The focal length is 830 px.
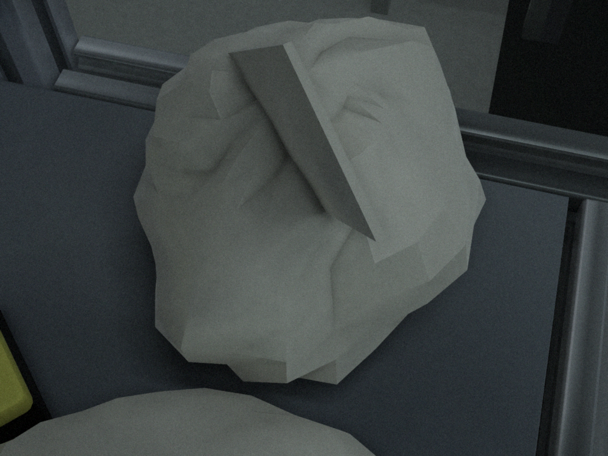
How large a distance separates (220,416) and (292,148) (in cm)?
7.0

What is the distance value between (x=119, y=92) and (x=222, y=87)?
115 millimetres

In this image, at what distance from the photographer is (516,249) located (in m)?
0.28

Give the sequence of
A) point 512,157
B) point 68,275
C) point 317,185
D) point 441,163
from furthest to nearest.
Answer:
point 512,157, point 68,275, point 441,163, point 317,185

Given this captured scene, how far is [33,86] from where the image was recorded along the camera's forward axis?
1.053 feet

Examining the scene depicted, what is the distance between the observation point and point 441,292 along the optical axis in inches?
10.66

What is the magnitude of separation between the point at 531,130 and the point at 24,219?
18.5 centimetres

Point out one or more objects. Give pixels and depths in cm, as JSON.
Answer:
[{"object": "large crumpled paper", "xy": [253, 183], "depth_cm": 20.8}]

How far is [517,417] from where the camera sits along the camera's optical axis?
24.9 cm

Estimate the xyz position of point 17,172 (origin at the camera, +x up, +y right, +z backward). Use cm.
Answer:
(2.0, -10.4, -29.9)

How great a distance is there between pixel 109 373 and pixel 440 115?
5.05 inches

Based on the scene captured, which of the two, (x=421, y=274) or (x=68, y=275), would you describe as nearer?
(x=421, y=274)

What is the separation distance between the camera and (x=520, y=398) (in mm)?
252

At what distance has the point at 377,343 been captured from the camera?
231 mm

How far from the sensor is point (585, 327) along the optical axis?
0.26 metres

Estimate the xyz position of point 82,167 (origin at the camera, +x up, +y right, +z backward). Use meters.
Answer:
(0.022, -0.080, -0.300)

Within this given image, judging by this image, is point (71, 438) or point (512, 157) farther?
point (512, 157)

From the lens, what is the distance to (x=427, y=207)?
0.21 metres
